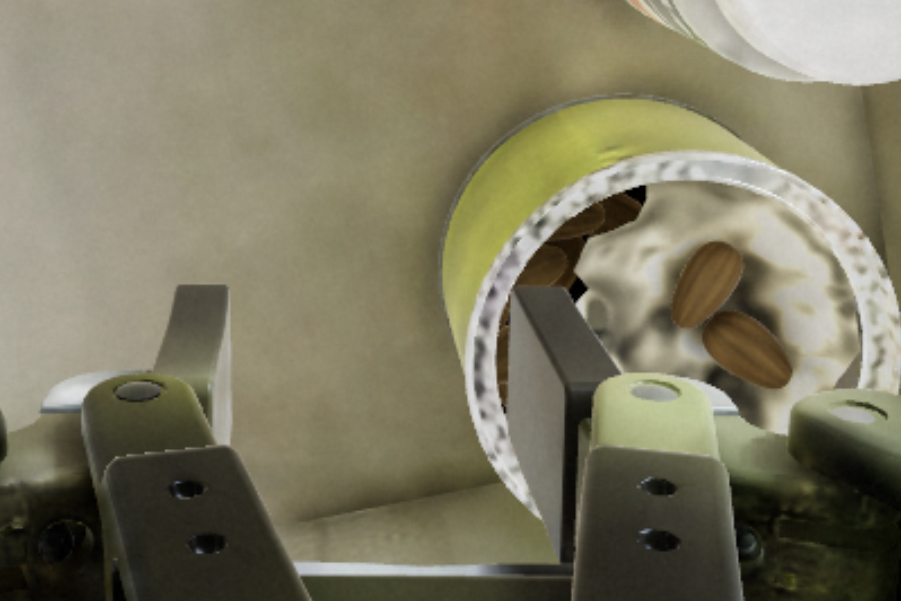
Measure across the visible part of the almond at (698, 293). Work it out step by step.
True size ~ 2.0 cm
Opposite edges: (677, 325), (731, 244)
Apparent size = sqrt((731 - 677)**2 + (325 - 244)**2) = 97 px
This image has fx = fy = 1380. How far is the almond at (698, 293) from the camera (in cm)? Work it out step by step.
Depth = focal length * true size / apparent size = 1380 * 2.0 / 97 = 28.5 cm
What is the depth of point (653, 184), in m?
0.274
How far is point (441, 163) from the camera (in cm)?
32.3
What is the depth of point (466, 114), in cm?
32.1
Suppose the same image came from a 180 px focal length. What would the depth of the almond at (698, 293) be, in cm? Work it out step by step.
Depth = focal length * true size / apparent size = 180 * 2.0 / 97 = 3.7 cm
